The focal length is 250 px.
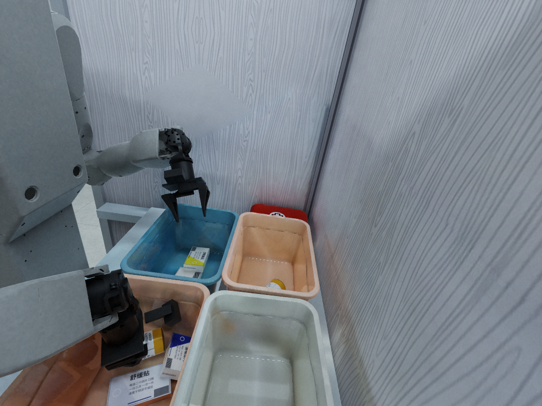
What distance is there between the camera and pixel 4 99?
396 millimetres

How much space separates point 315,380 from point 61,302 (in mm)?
398

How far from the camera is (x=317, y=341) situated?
0.449 metres

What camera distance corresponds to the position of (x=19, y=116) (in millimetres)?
424

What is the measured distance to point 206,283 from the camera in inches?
21.25

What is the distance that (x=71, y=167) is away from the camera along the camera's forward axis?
55.3cm

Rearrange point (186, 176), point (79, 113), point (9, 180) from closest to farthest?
point (9, 180), point (186, 176), point (79, 113)

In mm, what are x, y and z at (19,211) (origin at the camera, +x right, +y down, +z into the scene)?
(-464, 16, 452)

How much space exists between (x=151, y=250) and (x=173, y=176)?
9.30 inches

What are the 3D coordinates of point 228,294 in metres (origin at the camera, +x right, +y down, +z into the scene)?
(-0.089, 0.192, 0.512)

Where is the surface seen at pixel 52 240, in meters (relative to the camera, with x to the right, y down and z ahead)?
(-0.538, 0.093, 0.604)

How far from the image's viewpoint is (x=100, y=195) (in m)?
1.111

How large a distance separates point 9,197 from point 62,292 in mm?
268

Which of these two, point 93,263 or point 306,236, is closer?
point 306,236

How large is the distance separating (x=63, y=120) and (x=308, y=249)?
650 millimetres

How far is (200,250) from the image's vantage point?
0.827m

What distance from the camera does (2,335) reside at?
0.818 ft

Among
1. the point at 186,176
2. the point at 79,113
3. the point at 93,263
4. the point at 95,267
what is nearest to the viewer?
the point at 95,267

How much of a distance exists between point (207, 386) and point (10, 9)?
748 millimetres

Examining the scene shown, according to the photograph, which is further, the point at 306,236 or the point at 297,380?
the point at 306,236

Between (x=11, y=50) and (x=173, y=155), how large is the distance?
335 millimetres

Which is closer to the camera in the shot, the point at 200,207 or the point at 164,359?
the point at 164,359

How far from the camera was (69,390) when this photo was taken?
425 mm
